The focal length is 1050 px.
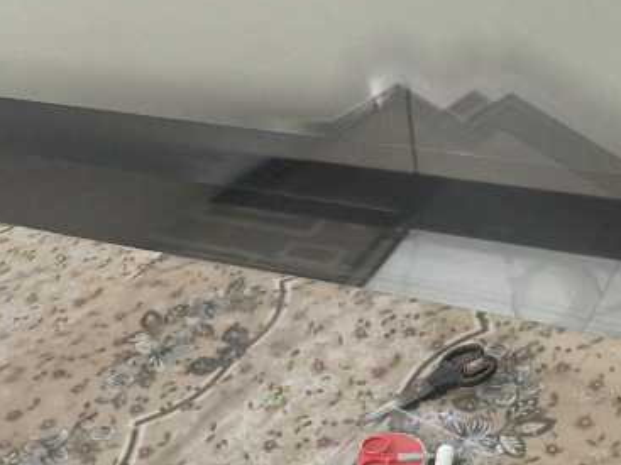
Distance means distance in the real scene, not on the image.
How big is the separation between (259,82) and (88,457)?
4.980 feet

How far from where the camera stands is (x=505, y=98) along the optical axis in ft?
6.281

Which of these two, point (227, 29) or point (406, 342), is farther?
point (227, 29)

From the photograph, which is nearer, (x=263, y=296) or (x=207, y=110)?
(x=263, y=296)

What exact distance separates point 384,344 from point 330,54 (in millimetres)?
1336

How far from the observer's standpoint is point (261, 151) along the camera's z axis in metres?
2.296

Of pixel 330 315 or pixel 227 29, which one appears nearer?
pixel 330 315

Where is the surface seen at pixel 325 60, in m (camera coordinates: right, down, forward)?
(0.031, -0.339, 2.074)

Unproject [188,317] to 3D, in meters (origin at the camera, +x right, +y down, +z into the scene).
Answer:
(-0.100, 0.070, 0.870)

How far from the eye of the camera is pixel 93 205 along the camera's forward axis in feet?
7.987

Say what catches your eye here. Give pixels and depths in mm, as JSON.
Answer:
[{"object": "black handled scissors", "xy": [435, 379], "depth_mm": 741}, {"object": "small red handled scissors", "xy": [381, 457], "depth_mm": 680}]

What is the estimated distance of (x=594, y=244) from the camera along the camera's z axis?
1.988 metres

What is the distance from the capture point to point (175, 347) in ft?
2.750

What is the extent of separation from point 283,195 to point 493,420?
1.651m

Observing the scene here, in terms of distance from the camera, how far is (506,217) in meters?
2.059

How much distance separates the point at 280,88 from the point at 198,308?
1344 millimetres

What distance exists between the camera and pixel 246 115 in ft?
7.420

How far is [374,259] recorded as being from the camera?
6.927 feet
